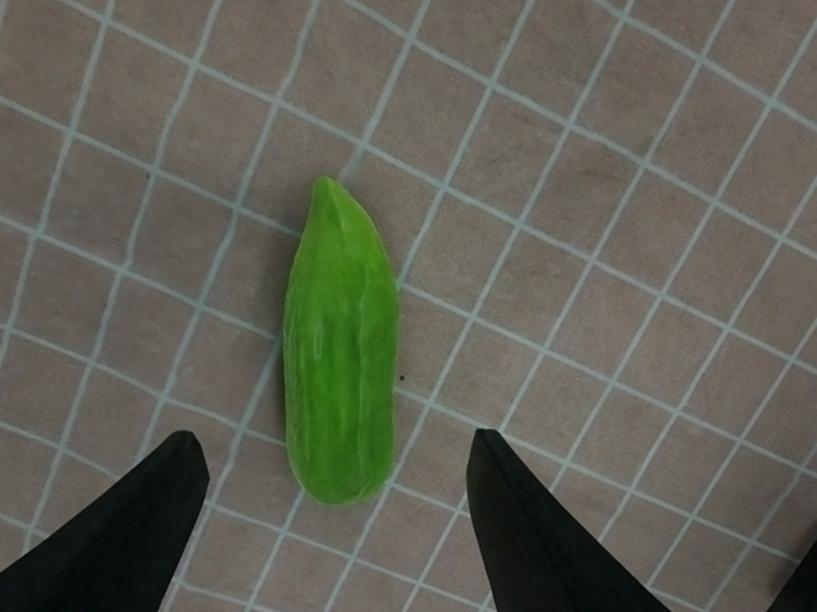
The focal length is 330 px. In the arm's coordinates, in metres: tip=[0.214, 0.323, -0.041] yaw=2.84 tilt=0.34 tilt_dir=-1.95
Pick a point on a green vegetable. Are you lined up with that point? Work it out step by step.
Green vegetable: at (351, 417)
Spot straight below the gripper: (344, 422)
Offset right in the picture ≈ 0.003 m
Offset up in the picture ≈ 0.002 m
Picture right, in the arm's axes = (cos(yaw), sin(yaw)) = (cos(2.84), sin(2.84)) = (-0.955, 0.297)
Picture up, in the arm's axes = (-sin(yaw), cos(yaw)) = (-0.297, -0.955)
Move = offset right × picture right + offset up × picture up = 0.003 × (-0.955, 0.297) + 0.002 × (-0.297, -0.955) = (-0.003, -0.001) m
Target = tip + move = (0.214, 0.323) + (-0.003, -0.001) = (0.211, 0.322) m
Length of the move = √((-0.003)² + (-0.001)²) = 0.003 m
Lined up (within 0.02 m)? 0.003 < 0.02, so yes
